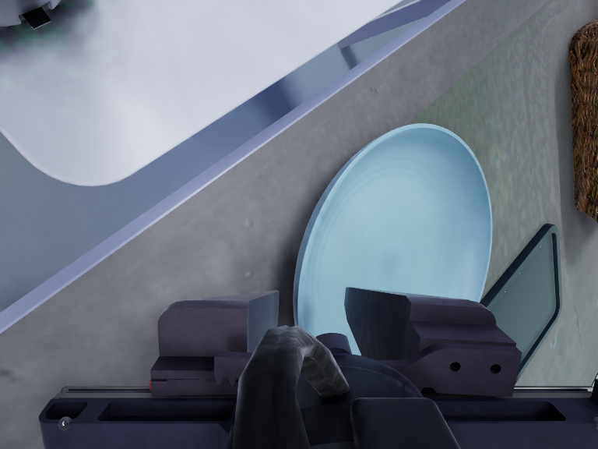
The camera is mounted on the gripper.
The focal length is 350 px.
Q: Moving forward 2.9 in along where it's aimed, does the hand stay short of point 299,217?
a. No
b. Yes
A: a
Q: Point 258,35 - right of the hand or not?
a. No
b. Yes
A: a
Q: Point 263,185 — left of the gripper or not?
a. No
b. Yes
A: b
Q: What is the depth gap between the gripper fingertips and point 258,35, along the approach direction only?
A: 8 mm
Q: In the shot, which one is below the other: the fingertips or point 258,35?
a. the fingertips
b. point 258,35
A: a
